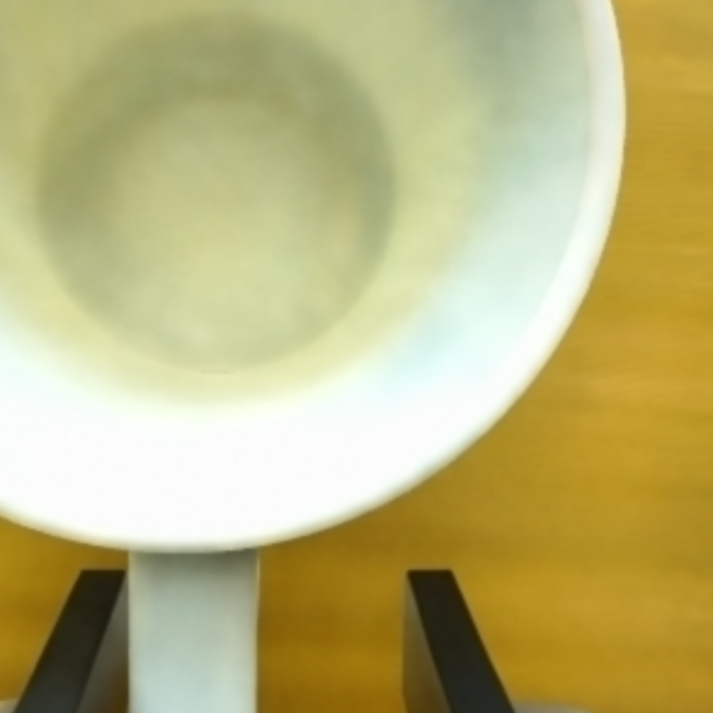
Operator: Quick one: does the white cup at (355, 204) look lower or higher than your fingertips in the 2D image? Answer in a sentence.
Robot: The white cup at (355, 204) is higher in the 2D image.
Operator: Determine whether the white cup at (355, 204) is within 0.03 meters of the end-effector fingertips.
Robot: No
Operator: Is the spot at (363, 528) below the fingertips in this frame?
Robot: No.
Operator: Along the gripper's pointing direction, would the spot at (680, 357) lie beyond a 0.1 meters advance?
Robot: No
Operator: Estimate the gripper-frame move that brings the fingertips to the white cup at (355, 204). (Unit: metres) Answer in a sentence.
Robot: In the end effector's own frame, reaching the white cup at (355, 204) takes a move of 0.018 meters right, 0.063 meters up and 0.051 meters forward.
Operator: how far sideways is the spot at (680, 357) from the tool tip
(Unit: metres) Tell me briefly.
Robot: 0.094 meters right.
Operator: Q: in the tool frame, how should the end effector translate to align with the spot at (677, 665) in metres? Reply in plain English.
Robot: 0.092 meters right and 0.040 meters down to line up with the spot at (677, 665).
